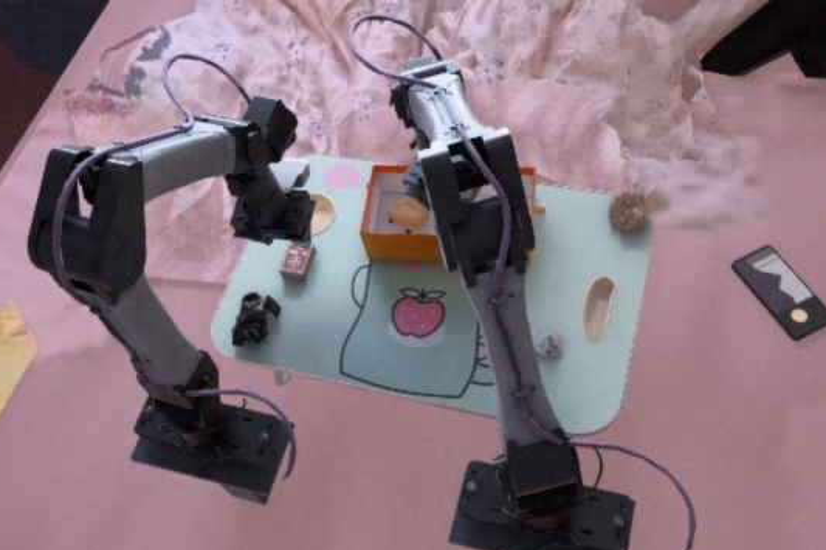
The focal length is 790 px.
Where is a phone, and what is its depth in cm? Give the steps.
Position in the image: (781, 293)
Endpoints: (750, 253), (816, 331)
Span in pixels = sqrt((816 - 750)^2 + (331 - 253)^2) = 102 px
Physical span ≈ 15.8 cm
Distance from the camera = focal length * physical span / span in pixels = 790 * 15.8 / 102 = 122.4 cm
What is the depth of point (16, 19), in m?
2.309
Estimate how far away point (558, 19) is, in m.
1.498
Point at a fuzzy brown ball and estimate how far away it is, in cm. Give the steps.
Position in the image: (633, 214)
Endpoints: (613, 196), (641, 225)
Span in pixels = sqrt((641 - 613)^2 + (225 - 196)^2) = 40 px
Physical span ≈ 5.9 cm
Distance from the camera = focal length * physical span / span in pixels = 790 * 5.9 / 40 = 116.5 cm
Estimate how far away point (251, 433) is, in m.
1.055
